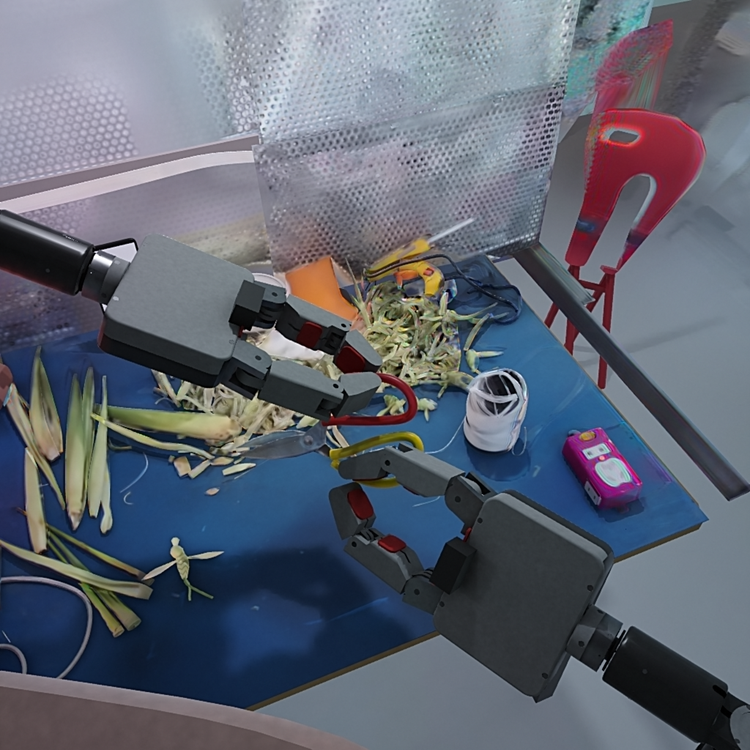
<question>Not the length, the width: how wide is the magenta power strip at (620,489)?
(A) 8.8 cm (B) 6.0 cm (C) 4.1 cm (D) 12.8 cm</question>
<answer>(B) 6.0 cm</answer>
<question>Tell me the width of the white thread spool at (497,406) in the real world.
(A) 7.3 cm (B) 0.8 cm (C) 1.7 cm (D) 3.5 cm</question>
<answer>(A) 7.3 cm</answer>
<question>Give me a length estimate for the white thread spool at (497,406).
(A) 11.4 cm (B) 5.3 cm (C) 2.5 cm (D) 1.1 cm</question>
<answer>(A) 11.4 cm</answer>
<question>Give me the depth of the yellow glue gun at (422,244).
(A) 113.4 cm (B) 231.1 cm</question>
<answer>(A) 113.4 cm</answer>
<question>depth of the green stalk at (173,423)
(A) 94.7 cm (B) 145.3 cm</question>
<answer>(A) 94.7 cm</answer>
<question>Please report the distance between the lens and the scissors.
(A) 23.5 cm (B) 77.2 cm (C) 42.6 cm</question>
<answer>(B) 77.2 cm</answer>
